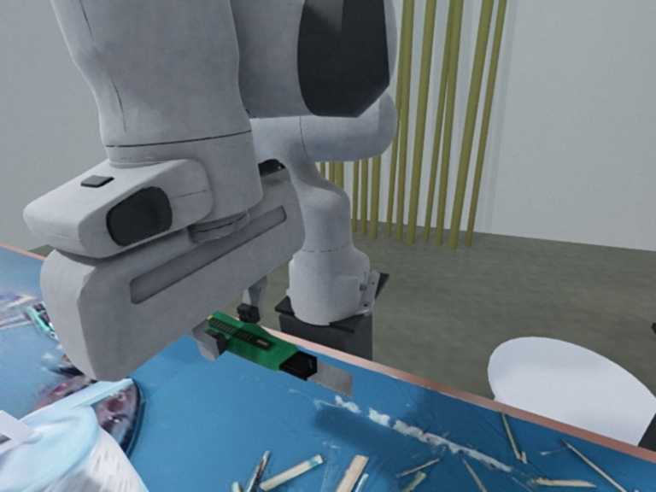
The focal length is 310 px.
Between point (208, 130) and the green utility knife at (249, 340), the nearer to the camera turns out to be point (208, 130).
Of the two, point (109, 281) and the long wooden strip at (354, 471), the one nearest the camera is point (109, 281).
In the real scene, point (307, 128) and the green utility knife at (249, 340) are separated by 30.3 centimetres, point to point.
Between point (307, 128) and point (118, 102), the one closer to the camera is point (118, 102).
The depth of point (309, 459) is 34.7 centimetres.
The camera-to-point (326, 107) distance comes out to 22.6 centimetres.
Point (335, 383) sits 21.7 centimetres from the camera.
